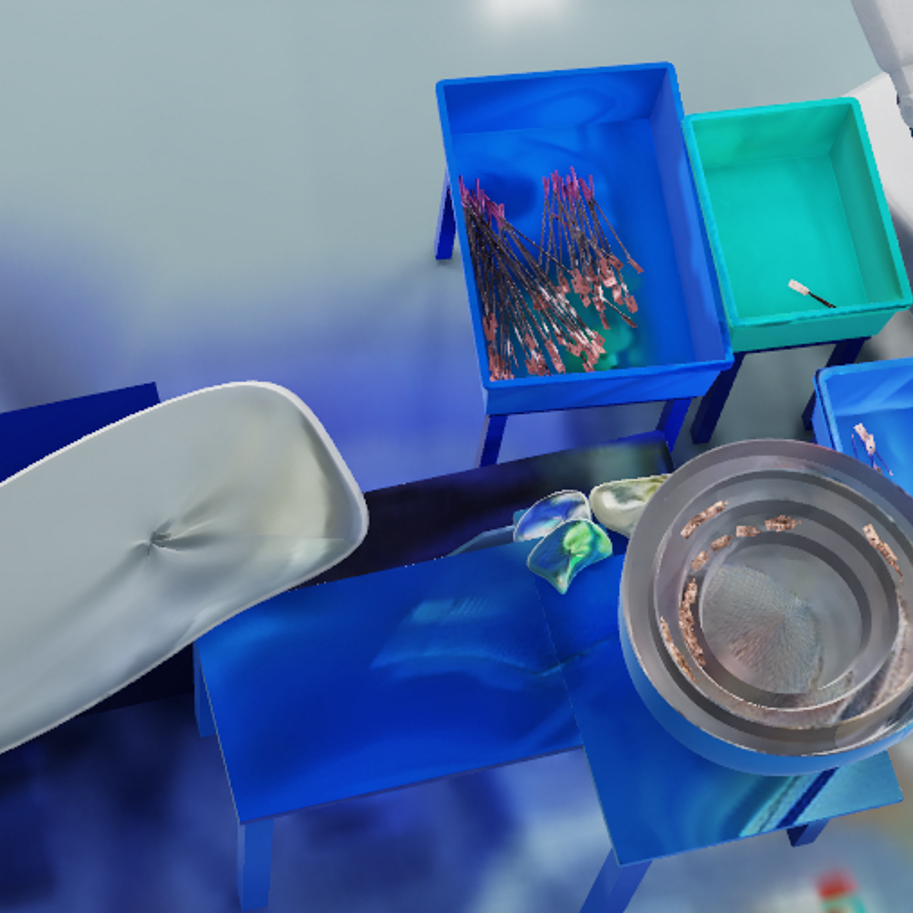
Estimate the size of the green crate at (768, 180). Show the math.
Real size ~ 42.2 cm
Edges: (773, 104), (826, 341)
Size in the image = sqrt((826 - 773)**2 + (341 - 104)**2) = 243 px
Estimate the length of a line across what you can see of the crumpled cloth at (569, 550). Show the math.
Real size ~ 12.4 cm
Edges: (540, 576), (598, 527)
Size in the image = sqrt((598 - 540)**2 + (576 - 527)**2) = 76 px
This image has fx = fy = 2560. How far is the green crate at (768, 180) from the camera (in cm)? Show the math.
Distance from the camera = focal length * real size / size in the image = 2560 * 42.2 / 243 = 444.6 cm
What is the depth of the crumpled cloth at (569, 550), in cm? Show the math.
Distance from the camera = focal length * real size / size in the image = 2560 * 12.4 / 76 = 417.7 cm
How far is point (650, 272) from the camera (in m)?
4.447
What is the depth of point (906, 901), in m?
4.405
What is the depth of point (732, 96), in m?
5.044
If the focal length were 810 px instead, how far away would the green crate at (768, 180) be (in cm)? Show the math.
Distance from the camera = focal length * real size / size in the image = 810 * 42.2 / 243 = 140.7 cm
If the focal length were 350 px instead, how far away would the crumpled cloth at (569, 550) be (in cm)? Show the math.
Distance from the camera = focal length * real size / size in the image = 350 * 12.4 / 76 = 57.1 cm
